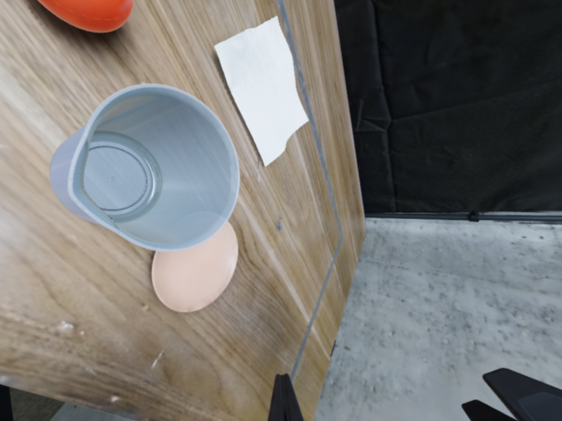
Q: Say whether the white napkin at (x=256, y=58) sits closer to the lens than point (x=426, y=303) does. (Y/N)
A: Y.
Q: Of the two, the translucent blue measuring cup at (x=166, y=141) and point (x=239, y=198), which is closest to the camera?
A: The translucent blue measuring cup at (x=166, y=141).
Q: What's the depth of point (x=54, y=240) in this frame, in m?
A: 0.125 metres.
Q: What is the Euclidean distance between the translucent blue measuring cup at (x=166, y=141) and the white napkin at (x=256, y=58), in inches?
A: 7.6 inches.
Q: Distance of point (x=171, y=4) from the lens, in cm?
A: 17.9 centimetres.
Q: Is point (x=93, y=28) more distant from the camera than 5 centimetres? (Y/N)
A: Y.
